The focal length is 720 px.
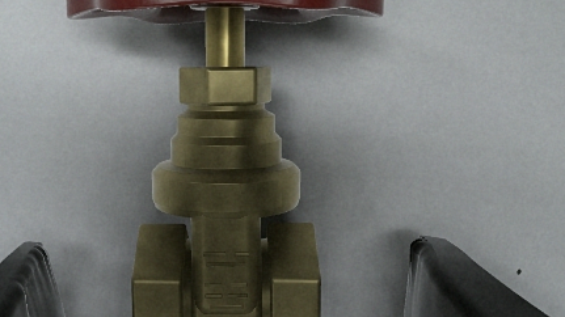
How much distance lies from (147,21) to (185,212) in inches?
1.76

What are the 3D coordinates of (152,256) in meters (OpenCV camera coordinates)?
(-0.022, 0.016, 0.119)

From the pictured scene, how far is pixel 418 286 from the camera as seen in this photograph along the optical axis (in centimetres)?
12.4

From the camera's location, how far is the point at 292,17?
0.465 ft

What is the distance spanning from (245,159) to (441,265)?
0.036 metres

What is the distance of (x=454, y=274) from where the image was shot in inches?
4.46

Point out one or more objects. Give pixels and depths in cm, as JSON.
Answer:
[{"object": "brass gate valve", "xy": [220, 131], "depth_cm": 11.6}]

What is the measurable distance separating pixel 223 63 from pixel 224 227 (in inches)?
1.08

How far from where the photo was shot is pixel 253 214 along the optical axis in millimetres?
115

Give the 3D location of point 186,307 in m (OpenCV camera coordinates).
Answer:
(-0.016, 0.025, 0.118)

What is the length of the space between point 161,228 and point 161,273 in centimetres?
1.1

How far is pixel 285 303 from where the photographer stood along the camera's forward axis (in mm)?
117

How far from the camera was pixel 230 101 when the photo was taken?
117mm

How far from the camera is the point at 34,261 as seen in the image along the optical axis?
11.5cm

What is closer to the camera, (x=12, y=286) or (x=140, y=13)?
(x=12, y=286)

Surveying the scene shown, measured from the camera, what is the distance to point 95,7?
10.8 centimetres

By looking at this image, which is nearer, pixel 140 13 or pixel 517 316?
pixel 517 316
